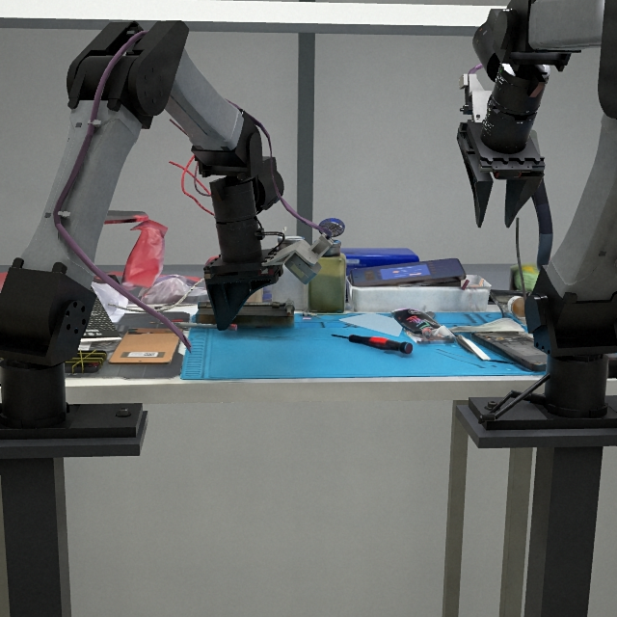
1. depth check: the surface at 616,413 vs the tan phone screen panel @ 148,350, which is farther
The tan phone screen panel @ 148,350.
2. which one closer to camera, the red plastic bag @ 143,258 or the surface at 142,114?
The surface at 142,114.
3. What's the camera depth reading for the surface at 47,324, in inches? Roughly is fine.
35 in.
4. How far away from the viewer does the translucent plastic sheet @ 383,321 sit, in inches? Roughly is fine.
55 in.
5. Depth to the dark touchscreen gadget @ 431,276, please. (Unit: inches) Roughly is fine.
58 in.
6. Could you estimate how far the surface at 543,201 is from the camera, in inches? Roughly is fine.
50 in.
7. camera to the surface at 50,400 distance pls
(Unit: inches) Roughly is fine.
36 in.
